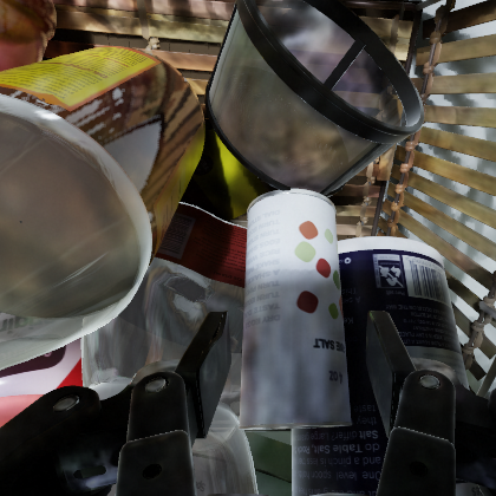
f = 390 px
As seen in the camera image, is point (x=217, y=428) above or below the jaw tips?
Below.
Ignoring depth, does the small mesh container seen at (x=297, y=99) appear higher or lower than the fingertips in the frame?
Higher.
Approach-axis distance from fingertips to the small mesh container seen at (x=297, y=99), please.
Around 1.0cm.
